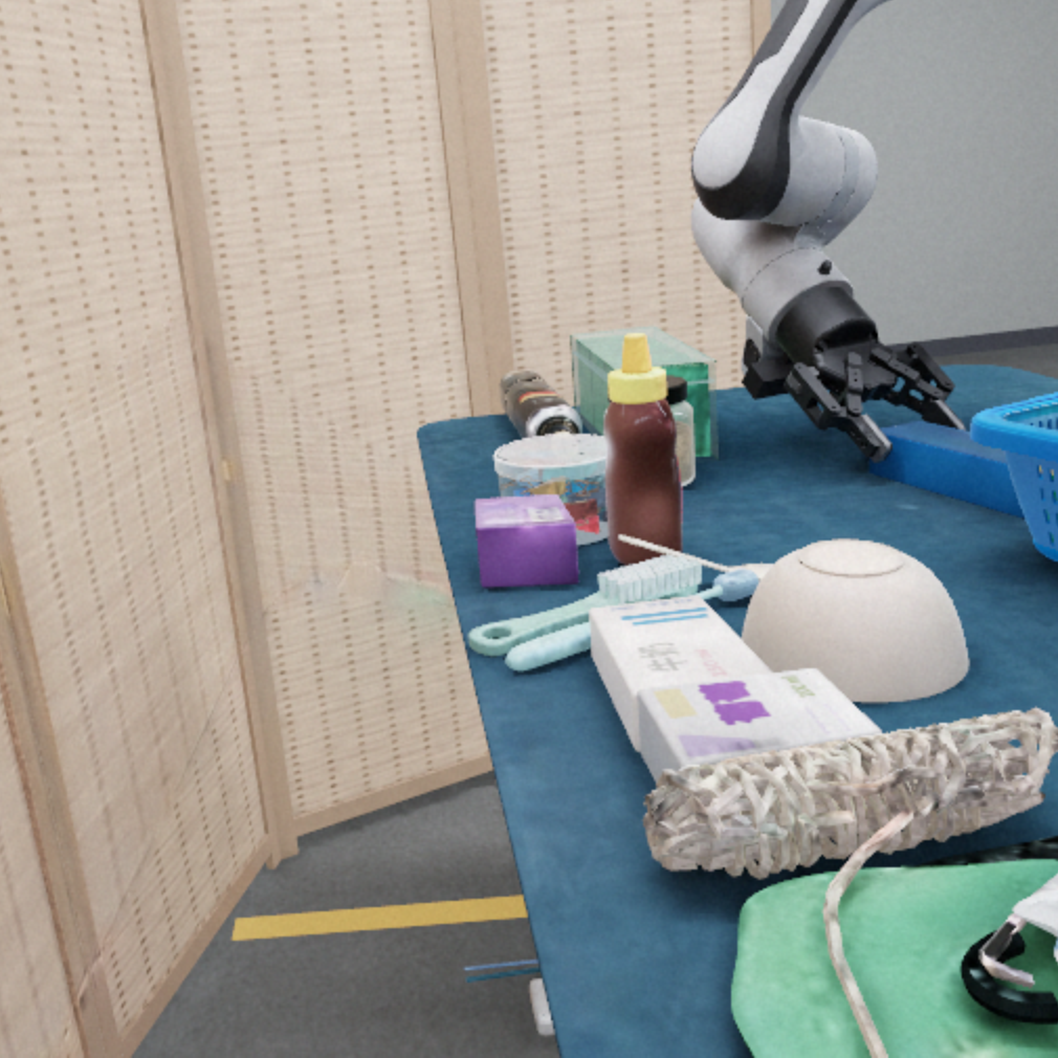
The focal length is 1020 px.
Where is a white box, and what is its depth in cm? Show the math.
Position in the image: (688, 648)
Endpoints: (605, 686), (718, 617)
Size in pixels = √((718 - 605)² + (686 - 617)²) = 132 px
Actual size ≈ 7.4 cm
Depth = focal length × actual size / size in pixels = 1020 × 7.4 / 132 = 57.2 cm
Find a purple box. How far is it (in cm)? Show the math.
Position in the image: (514, 541)
Endpoints: (478, 543), (575, 538)
Size in pixels = √((575 - 478)² + (543 - 538)²) = 97 px
Actual size ≈ 6.8 cm
Depth = focal length × actual size / size in pixels = 1020 × 6.8 / 97 = 71.5 cm
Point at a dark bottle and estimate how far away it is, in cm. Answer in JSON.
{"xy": [535, 394], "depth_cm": 109.6}
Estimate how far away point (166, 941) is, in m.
1.335
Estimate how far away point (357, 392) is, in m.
1.542
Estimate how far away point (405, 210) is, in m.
1.515
